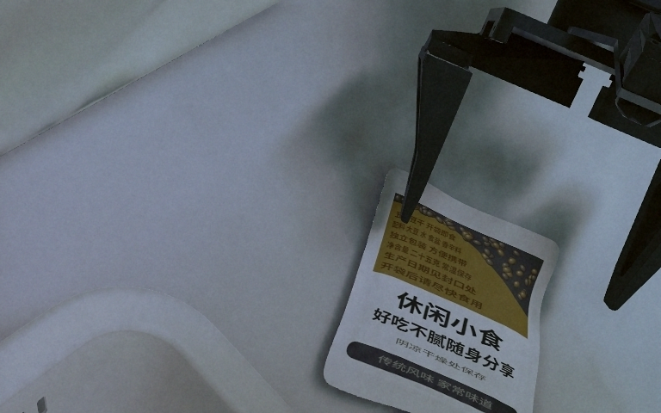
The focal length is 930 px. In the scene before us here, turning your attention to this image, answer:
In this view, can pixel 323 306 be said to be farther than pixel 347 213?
No

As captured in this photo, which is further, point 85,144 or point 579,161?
point 579,161

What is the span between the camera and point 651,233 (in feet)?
1.392

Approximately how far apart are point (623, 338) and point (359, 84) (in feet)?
0.625

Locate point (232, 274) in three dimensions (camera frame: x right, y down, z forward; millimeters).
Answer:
(-44, 31, 418)

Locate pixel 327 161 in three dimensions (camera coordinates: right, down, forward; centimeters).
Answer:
(-0.2, -2.3, 46.4)

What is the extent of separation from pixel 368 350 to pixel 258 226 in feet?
0.256

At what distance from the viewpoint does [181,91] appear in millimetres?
454

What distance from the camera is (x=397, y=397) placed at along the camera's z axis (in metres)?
0.407

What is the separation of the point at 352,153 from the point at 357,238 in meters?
0.048

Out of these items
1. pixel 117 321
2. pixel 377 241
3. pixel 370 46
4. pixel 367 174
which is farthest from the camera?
pixel 370 46

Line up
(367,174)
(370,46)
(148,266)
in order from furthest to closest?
(370,46)
(367,174)
(148,266)

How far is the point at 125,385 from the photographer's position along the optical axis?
29.9 cm

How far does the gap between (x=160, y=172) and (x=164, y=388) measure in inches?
6.15

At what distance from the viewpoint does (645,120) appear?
0.315 meters

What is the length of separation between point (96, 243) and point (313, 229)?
0.102 m

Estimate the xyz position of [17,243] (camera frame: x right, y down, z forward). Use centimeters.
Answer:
(-13.2, 1.5, 39.1)

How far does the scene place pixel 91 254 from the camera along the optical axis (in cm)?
40.0

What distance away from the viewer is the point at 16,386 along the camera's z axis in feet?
0.850

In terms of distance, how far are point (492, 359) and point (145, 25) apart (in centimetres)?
21.8

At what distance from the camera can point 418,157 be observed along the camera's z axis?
394 mm

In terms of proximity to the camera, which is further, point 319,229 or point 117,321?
point 319,229

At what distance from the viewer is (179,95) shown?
45.3 cm
